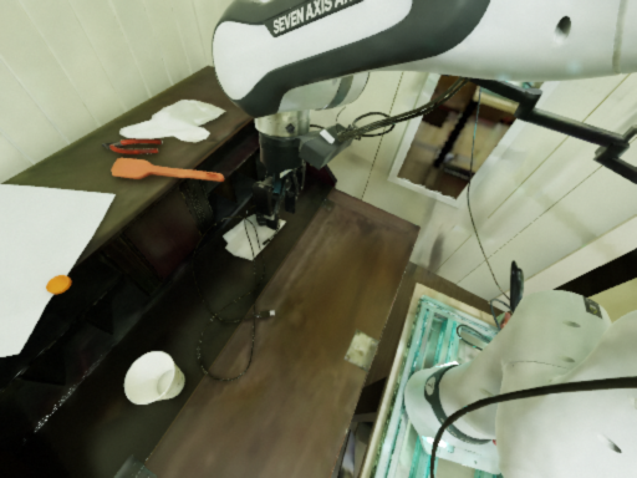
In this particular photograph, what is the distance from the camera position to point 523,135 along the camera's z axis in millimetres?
967

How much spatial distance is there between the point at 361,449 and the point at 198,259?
3.684 feet

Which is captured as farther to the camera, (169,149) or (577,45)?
(169,149)

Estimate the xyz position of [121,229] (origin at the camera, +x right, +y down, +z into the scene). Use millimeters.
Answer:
(-380, -18, 526)

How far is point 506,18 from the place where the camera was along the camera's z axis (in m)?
0.144

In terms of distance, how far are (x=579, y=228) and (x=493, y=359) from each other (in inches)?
42.89

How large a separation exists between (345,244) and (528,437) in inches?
24.75

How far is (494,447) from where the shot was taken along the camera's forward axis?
49.4cm

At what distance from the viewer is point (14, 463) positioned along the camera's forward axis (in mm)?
500

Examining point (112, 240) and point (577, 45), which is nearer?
point (577, 45)

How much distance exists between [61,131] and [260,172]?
0.524 metres

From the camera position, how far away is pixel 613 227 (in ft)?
3.381

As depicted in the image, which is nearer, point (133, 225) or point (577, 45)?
point (577, 45)

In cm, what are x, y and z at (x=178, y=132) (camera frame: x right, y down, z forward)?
(-34.9, -26.5, 68.1)

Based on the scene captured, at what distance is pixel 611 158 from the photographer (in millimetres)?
583

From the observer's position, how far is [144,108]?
72.2cm

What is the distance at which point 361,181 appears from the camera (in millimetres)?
1506

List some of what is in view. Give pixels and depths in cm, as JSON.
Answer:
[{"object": "crumpled white tissue", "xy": [193, 115], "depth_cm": 70.6}, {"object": "usb cable", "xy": [266, 313], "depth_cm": 70.6}, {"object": "orange spatula", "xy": [123, 166], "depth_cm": 58.9}, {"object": "red handled pliers", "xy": [108, 146], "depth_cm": 62.2}, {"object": "paper cup", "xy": [159, 371], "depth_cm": 59.7}]
